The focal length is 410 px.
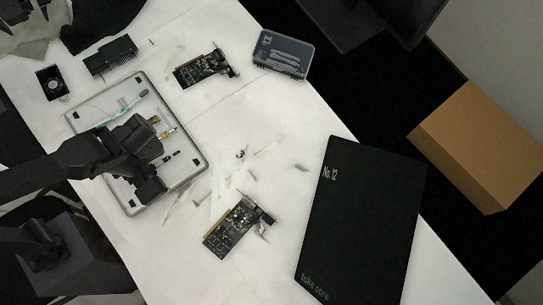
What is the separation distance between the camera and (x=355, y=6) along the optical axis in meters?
1.20

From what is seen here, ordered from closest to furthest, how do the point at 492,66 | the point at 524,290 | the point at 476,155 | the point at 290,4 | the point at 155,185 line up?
the point at 155,185 < the point at 476,155 < the point at 492,66 < the point at 290,4 < the point at 524,290

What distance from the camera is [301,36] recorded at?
1.18 meters

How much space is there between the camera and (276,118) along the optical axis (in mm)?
1089

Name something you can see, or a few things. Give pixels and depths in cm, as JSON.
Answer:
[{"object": "flat black box", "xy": [344, 224], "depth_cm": 99.7}, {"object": "brown carton", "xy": [452, 140], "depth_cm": 100.2}, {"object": "black graphics card", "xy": [242, 219], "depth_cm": 99.3}, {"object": "lidded tool case", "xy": [293, 53], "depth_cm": 110.6}, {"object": "large black heatsink", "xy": [110, 52], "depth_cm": 108.2}]

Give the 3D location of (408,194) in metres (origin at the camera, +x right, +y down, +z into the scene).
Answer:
(0.346, 0.106, 1.032)

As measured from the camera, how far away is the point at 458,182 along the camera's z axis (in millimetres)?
1036

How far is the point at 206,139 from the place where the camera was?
105.8cm

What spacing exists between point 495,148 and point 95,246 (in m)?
1.02

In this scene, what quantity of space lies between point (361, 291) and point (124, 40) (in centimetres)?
88.1

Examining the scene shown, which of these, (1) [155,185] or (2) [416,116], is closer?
(1) [155,185]

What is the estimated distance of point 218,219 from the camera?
99.5 centimetres

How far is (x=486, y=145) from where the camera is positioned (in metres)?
1.00

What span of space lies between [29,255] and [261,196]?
0.51m

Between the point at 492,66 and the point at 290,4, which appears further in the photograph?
the point at 290,4

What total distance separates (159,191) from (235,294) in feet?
0.97

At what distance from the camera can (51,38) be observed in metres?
1.12

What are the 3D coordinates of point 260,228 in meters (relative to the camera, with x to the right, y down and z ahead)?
(-0.025, 0.180, 0.971)
